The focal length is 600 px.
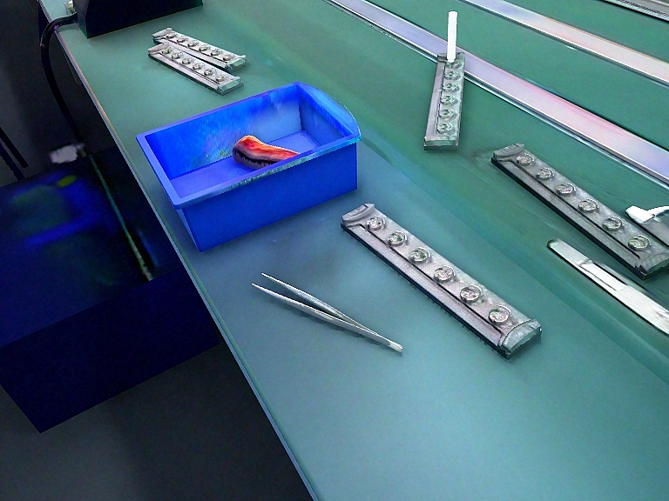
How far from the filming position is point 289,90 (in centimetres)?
70.1

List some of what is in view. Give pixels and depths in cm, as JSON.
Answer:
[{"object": "dark box machine", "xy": [96, 10], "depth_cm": 105.2}, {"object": "grey metal bar", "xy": [444, 100], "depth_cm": 74.7}, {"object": "blue plastic bin", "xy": [218, 213], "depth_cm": 58.4}]

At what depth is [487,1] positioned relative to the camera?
100.2cm

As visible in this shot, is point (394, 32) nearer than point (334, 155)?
No

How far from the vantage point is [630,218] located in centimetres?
57.6

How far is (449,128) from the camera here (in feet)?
2.301

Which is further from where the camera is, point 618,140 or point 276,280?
point 618,140

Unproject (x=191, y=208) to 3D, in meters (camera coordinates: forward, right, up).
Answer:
(0.565, -0.136, 0.040)

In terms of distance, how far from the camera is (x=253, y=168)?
0.685 meters

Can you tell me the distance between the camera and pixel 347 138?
1.977ft

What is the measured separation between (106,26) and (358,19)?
45.6 cm

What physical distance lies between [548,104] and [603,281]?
0.302 m

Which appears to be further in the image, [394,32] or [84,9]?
[84,9]

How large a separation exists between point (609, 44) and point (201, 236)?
2.093 feet

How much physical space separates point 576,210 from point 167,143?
0.437m

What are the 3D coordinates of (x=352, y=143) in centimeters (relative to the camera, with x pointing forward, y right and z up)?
(61.3, 1.8, 11.0)

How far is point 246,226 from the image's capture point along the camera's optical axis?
2.009 feet

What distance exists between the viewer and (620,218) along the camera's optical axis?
55.7 centimetres
